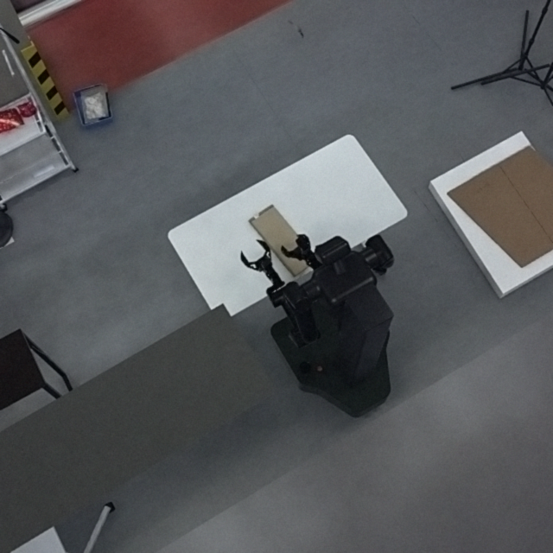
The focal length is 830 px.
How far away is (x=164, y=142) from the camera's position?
222.06 inches

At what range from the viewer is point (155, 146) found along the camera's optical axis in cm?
563.0

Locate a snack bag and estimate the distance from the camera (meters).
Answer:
(14, 121), 5.139 meters

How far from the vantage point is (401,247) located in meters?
5.316

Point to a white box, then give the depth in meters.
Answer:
[497, 263], 5.155 meters

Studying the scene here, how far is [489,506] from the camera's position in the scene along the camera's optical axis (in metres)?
4.740

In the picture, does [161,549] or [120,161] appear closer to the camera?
[161,549]

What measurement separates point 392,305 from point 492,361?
27.09 inches

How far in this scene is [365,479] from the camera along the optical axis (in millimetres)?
4813

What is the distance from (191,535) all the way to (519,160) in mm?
3112

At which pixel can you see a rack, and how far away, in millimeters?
(22, 140), 5141 millimeters

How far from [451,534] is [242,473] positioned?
1239 millimetres

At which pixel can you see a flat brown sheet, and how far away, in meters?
[486,197], 5.307 meters

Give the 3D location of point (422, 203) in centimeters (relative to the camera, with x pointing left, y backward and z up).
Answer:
(-95.7, -542.1, 47.7)

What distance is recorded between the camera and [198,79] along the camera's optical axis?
580.7 centimetres

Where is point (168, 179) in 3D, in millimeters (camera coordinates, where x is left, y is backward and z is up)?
(718, -5540, 649)

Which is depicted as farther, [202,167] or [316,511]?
[202,167]

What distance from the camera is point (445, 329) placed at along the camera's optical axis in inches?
201.42

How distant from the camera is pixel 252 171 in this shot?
18.179 feet

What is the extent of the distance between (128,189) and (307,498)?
231.5 cm

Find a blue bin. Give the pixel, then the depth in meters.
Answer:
[100,114], 5.634 meters

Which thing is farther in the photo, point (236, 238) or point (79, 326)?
point (79, 326)
